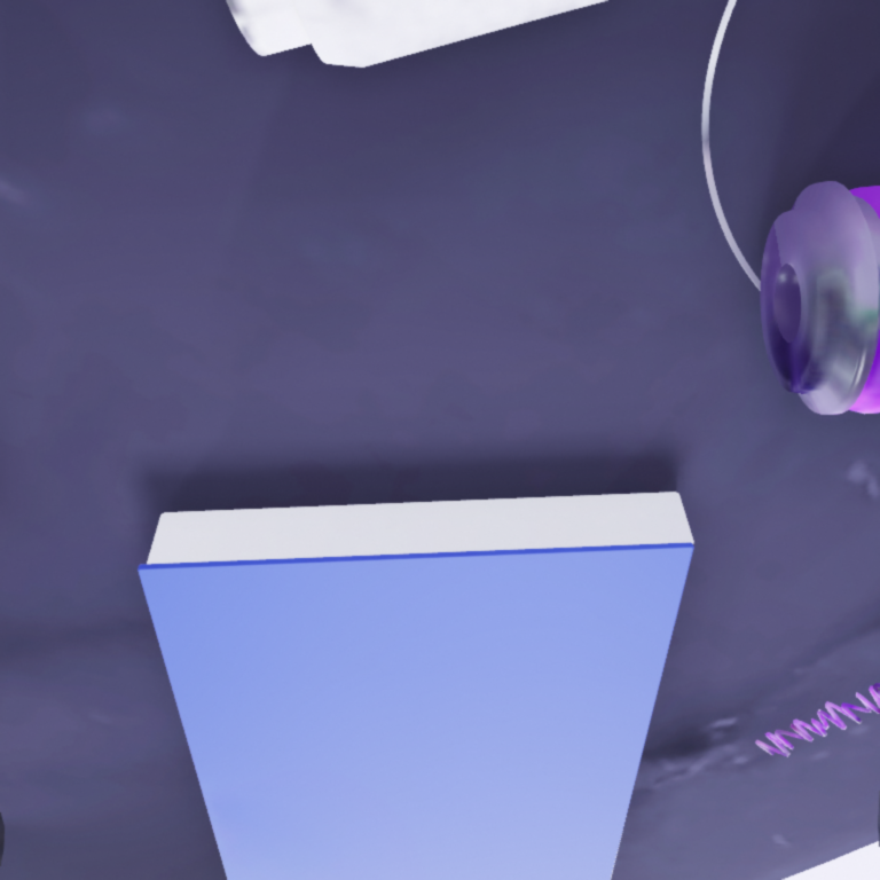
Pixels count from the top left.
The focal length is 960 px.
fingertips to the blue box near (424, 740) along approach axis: 2.1 cm
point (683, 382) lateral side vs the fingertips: right
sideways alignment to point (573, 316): right by 1.4 cm
